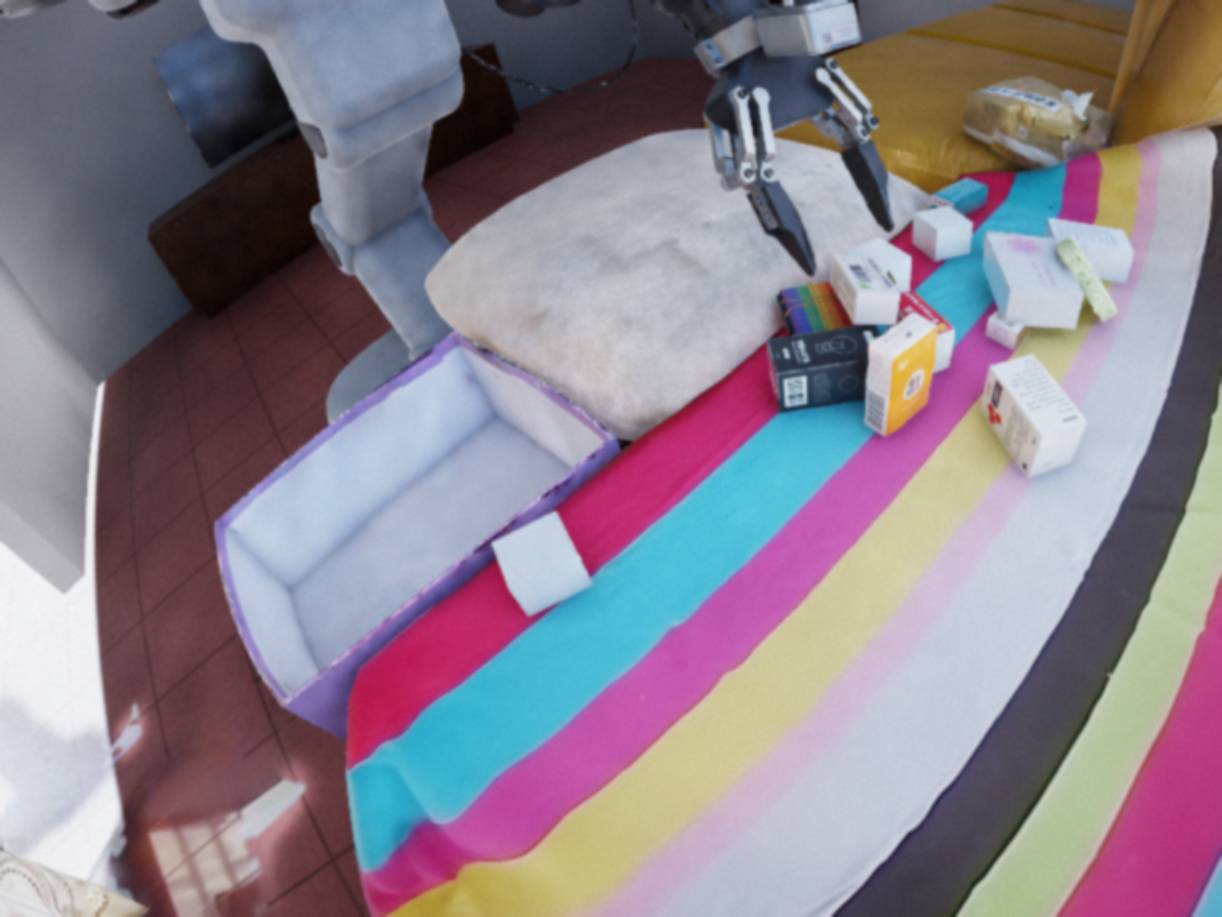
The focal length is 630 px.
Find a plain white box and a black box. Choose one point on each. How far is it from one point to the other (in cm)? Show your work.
Plain white box: at (535, 577), depth ≈ 35.4 cm
Black box: at (817, 366), depth ≈ 40.5 cm
Difference across the image ≈ 22.4 cm
Depth difference = 40.5 - 35.4 = 5.1 cm
Straight-line distance = √(difference across the image² + depth difference²) = √(22.4² + 5.1²) = 23.0 cm
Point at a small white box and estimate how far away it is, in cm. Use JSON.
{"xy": [934, 226], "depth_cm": 49.2}
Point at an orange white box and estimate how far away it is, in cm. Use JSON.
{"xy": [915, 355], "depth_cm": 35.8}
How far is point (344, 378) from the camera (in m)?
1.248
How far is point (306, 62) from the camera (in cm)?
53.3
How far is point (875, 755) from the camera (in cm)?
27.1
